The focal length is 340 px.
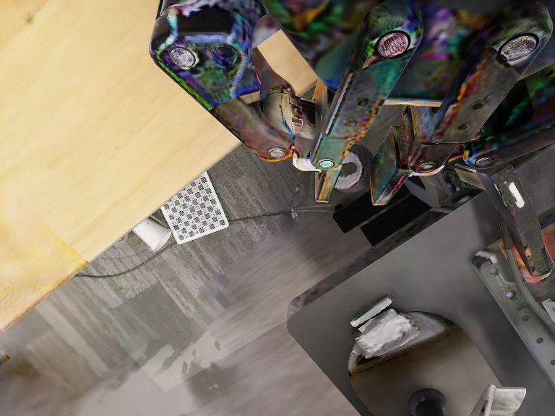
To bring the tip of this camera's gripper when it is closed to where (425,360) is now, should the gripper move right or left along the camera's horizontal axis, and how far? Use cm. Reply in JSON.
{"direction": "right", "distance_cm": 9.2}

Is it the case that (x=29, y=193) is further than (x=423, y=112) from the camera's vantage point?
Yes

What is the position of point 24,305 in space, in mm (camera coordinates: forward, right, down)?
(278, -207, 80)

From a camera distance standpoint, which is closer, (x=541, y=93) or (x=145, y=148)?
(x=541, y=93)

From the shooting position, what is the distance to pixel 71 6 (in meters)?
0.215

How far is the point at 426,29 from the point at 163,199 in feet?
0.694

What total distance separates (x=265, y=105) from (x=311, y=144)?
21 millimetres

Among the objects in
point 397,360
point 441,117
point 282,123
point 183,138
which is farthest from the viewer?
point 397,360

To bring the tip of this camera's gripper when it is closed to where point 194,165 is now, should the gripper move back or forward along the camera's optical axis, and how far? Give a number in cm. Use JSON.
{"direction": "forward", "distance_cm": 7.1}

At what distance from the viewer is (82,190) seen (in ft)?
0.814

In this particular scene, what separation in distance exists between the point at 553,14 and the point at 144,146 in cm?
22.6

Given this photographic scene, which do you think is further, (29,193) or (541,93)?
(29,193)

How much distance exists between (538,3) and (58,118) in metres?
0.265

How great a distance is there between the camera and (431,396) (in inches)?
11.74

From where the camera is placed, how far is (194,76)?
8.4 cm

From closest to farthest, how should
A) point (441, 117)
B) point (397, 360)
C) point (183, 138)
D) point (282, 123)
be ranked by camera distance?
point (441, 117) → point (282, 123) → point (183, 138) → point (397, 360)

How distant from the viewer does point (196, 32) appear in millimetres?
73

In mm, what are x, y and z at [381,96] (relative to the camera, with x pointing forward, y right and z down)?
(83, 26, -27)

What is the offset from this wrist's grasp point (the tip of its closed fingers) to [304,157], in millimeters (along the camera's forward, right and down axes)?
(-39, -26, -8)

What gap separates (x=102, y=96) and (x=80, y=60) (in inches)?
1.01

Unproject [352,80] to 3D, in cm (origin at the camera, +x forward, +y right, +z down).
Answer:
(7.8, 1.7, -3.0)

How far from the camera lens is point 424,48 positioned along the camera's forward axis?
77mm

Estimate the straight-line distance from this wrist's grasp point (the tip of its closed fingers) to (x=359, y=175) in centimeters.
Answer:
0.7

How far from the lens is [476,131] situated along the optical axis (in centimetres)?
9.4

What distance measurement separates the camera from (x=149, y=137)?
0.235 m

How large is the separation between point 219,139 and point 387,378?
252mm

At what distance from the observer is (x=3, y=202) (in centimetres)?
25.4
